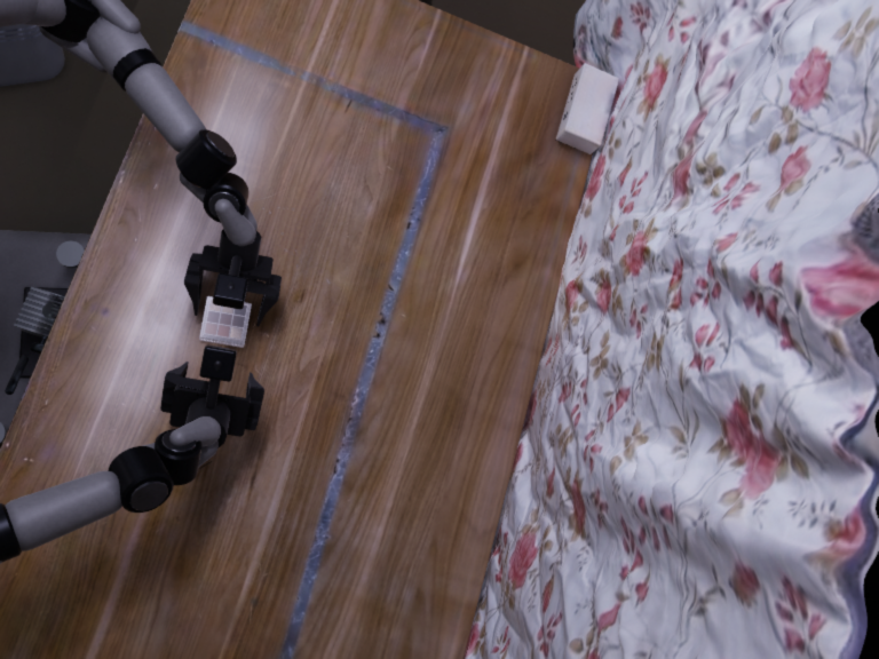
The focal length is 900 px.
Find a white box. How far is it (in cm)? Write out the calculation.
Pixel: (588, 86)
Endpoints: (576, 148), (599, 69)
Span in the image = √((599 - 576)² + (148 - 69)²) = 82 px
True span ≈ 14.6 cm
Depth = focal length · true span / span in the image = 900 · 14.6 / 82 = 160.2 cm
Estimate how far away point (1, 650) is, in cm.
123.2
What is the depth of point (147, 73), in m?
1.216
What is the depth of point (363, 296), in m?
1.456
